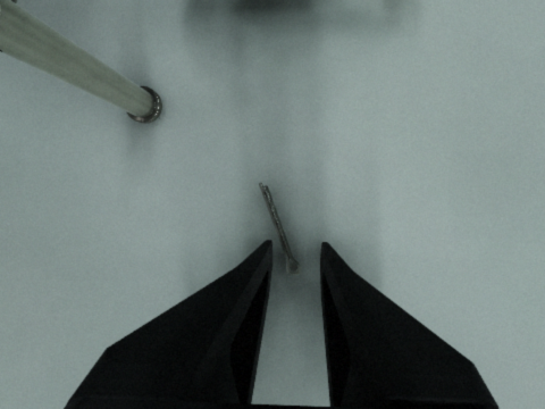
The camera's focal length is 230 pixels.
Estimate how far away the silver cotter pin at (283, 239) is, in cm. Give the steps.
Real size ≈ 4.9 cm
Edge pixels: (267, 186), (295, 275)
Size in the image = √((295 - 267)² + (275 - 186)²) = 93 px
Depth = focal length × real size / size in the image = 230 × 4.9 / 93 = 12.1 cm
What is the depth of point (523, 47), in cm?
11.8
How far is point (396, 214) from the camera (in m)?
0.122
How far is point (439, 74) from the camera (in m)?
0.119
